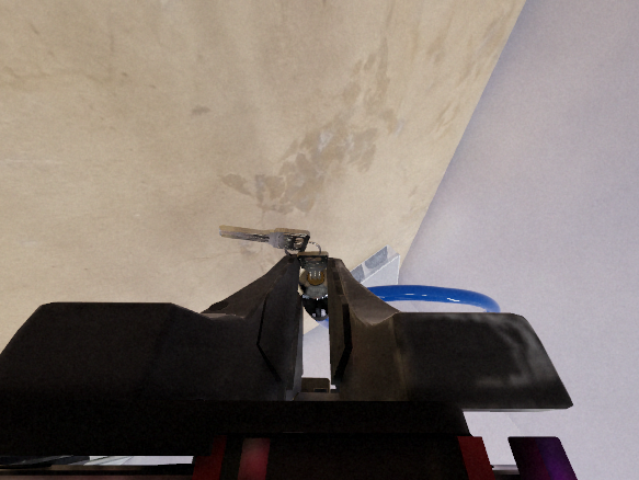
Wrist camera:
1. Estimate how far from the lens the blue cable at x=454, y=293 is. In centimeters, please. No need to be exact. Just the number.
19
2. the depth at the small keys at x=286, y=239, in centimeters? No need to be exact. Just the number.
13
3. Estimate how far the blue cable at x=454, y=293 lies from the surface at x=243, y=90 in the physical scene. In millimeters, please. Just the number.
210
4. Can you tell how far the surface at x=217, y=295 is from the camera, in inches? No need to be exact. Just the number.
13
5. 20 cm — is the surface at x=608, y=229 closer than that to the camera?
no
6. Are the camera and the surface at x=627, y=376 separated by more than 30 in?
no
